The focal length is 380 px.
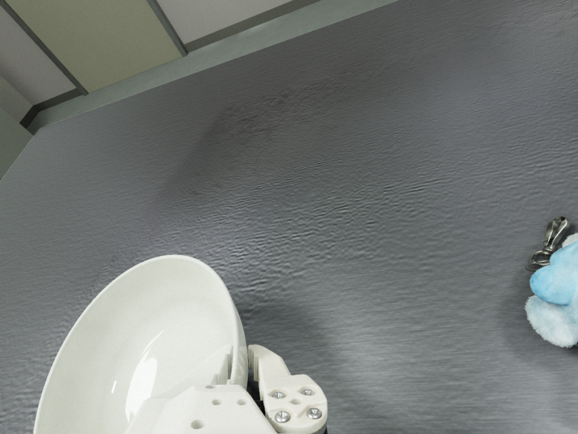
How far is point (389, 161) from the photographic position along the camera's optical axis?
0.986 ft

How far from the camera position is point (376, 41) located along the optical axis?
414mm

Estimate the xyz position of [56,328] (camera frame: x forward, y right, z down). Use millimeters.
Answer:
(332, -203, 97)

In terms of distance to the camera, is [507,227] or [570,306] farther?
[507,227]

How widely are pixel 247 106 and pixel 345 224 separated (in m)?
0.222

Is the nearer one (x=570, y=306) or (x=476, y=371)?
(x=570, y=306)

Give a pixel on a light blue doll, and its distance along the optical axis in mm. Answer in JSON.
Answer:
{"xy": [554, 291], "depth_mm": 168}

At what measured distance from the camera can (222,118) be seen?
1.443 ft

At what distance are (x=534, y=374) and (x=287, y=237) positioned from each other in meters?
0.174

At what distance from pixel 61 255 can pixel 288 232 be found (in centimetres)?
25.9

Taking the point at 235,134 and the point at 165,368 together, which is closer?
the point at 165,368

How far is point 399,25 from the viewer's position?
415mm

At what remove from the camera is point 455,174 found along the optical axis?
0.269 meters

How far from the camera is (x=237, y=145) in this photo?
0.395 m

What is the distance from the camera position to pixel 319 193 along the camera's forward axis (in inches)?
12.15

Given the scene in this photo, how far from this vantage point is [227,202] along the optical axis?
34.6 cm

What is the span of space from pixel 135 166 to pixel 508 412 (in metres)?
0.421

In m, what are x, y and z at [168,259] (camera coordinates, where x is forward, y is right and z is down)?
(0.232, -0.073, 0.026)
